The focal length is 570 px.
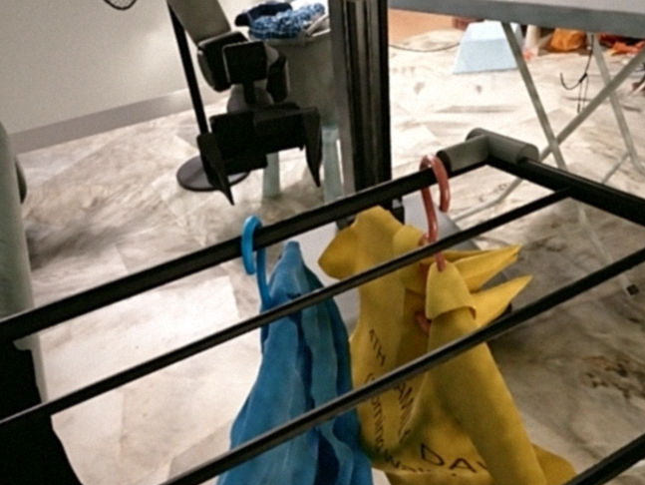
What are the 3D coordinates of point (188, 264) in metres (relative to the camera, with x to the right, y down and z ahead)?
(-0.094, 0.016, 0.400)

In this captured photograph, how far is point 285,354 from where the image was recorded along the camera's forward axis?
1.375 feet

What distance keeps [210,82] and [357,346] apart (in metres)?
0.401

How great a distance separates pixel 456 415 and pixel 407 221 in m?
1.074

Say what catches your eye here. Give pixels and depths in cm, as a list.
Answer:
- blue hanger hook [266, 300]: 45.2 cm

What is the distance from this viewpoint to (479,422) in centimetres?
46.2

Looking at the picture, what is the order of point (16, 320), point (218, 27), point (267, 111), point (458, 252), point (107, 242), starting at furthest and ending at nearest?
point (107, 242) → point (218, 27) → point (267, 111) → point (458, 252) → point (16, 320)

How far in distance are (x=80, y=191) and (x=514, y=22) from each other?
1767mm

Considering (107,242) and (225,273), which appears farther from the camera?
(107,242)

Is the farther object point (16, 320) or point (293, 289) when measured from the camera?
point (293, 289)

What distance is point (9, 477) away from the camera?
1.243ft

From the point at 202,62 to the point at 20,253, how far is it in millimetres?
799

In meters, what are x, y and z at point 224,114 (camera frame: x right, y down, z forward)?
(-0.106, -0.139, 0.632)

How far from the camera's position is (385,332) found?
69.1 cm

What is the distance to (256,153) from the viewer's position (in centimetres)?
66.0

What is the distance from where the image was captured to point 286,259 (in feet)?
1.758

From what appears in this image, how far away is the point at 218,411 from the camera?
1334mm

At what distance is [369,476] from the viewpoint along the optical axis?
735 mm
